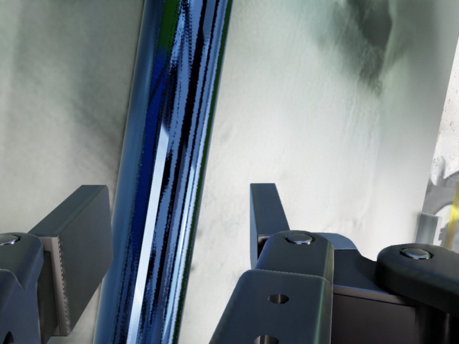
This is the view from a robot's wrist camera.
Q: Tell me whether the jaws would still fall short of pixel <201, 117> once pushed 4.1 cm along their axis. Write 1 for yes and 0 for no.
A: 1
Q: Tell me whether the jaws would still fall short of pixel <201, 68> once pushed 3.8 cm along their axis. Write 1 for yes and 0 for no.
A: 1
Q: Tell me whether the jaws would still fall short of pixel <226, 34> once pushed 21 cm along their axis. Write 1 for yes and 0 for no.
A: 0
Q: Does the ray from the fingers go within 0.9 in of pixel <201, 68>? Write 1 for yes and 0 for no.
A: 0
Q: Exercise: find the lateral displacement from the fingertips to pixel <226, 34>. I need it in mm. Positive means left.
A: -12
